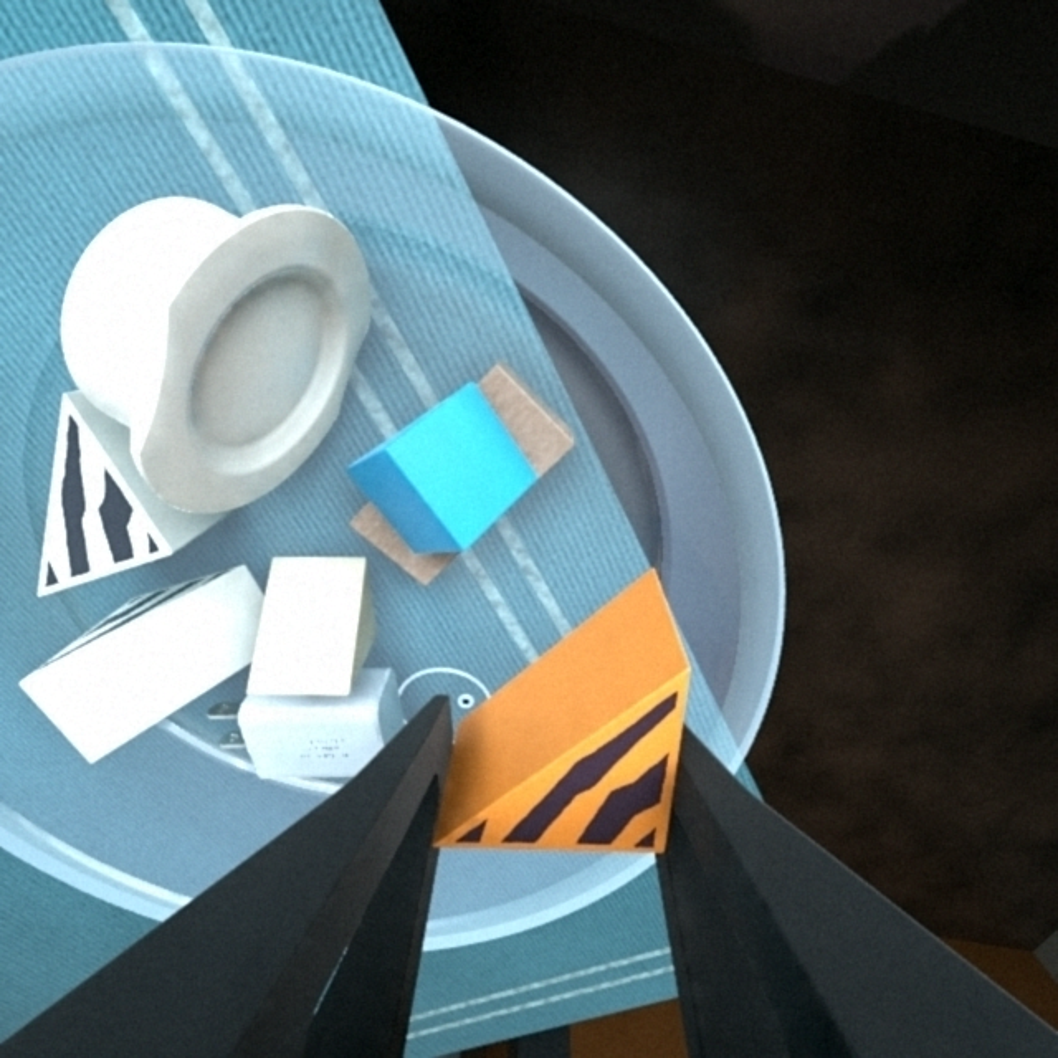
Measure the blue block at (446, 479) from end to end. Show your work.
Real size ≈ 3.8 cm
Opposite edges: (388, 520), (510, 436)
Apparent size = √((510 - 388)² + (520 - 436)²) = 148 px
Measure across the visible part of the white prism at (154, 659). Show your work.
Real size ≈ 3.6 cm
Opposite edges: (120, 607), (183, 705)
Apparent size = √((183 - 120)² + (705 - 607)²) = 117 px
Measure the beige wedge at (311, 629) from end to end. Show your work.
Real size ≈ 4.0 cm
Opposite edges: (310, 695), (314, 557)
Apparent size = √((314 - 310)² + (695 - 557)²) = 138 px
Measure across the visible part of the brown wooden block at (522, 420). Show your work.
Real size ≈ 2.7 cm
Opposite edges: (482, 377), (558, 459)
Apparent size = √((558 - 482)² + (459 - 377)²) = 112 px
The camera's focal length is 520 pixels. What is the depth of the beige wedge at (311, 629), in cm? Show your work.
Depth = focal length · real size / apparent size = 520 · 4.0 / 138 = 15.1 cm
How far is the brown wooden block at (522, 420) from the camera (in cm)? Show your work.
Depth = focal length · real size / apparent size = 520 · 2.7 / 112 = 12.5 cm
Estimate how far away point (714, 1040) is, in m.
0.072
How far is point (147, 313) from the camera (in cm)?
8.3
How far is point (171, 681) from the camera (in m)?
0.149
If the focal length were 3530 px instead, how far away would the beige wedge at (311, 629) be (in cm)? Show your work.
Depth = focal length · real size / apparent size = 3530 · 4.0 / 138 = 102.3 cm
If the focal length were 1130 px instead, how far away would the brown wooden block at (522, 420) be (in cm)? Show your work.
Depth = focal length · real size / apparent size = 1130 · 2.7 / 112 = 27.2 cm
